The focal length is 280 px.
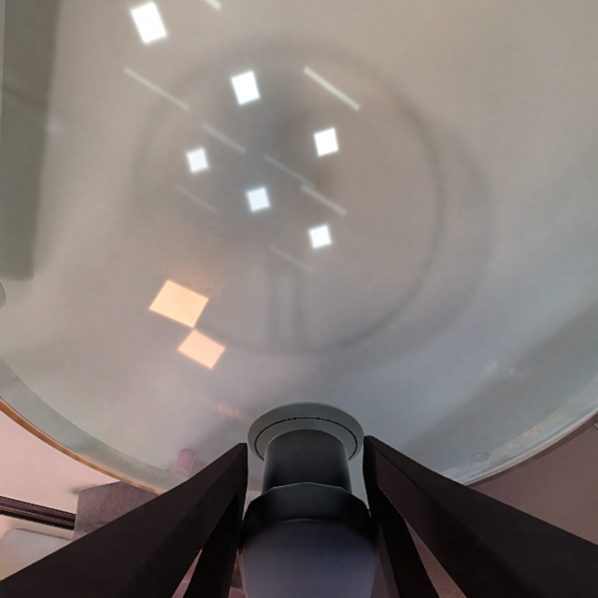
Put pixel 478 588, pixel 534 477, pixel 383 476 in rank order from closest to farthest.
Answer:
pixel 478 588 → pixel 383 476 → pixel 534 477

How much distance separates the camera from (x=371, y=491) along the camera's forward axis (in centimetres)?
8.5

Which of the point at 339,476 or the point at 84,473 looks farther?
the point at 84,473

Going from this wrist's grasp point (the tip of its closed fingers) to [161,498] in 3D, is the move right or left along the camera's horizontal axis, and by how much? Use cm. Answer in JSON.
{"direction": "left", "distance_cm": 2.9}

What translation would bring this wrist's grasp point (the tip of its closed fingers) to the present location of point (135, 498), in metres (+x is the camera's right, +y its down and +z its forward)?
(-0.325, 0.339, 0.462)

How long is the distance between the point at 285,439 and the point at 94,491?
0.74m

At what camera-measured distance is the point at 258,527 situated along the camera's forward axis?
0.07 m

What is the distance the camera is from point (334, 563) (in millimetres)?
80

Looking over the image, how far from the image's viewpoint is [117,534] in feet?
0.14

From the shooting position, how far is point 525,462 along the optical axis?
17.2 cm

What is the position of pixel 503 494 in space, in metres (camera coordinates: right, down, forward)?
(0.249, 0.239, 0.346)

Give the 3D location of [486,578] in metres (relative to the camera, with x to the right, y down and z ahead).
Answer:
(0.024, 0.036, 0.036)

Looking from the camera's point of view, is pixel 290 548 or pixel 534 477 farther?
pixel 534 477

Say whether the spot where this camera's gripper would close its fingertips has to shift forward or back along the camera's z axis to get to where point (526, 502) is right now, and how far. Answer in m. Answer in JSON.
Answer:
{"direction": "forward", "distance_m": 0.227}

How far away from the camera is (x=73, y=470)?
57.1 cm

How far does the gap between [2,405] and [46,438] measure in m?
0.03

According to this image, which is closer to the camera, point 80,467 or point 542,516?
point 542,516

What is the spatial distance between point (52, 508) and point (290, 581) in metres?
0.89

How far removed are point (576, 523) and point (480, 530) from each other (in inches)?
15.61

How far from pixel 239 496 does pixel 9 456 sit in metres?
0.76

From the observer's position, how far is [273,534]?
74mm

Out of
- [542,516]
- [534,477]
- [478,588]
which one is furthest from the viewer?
[534,477]

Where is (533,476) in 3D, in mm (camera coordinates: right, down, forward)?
(272, 206, 328)

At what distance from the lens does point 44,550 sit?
685 mm

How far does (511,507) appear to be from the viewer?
0.151 ft

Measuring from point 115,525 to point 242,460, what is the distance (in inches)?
1.78

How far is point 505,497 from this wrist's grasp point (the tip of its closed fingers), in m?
0.40
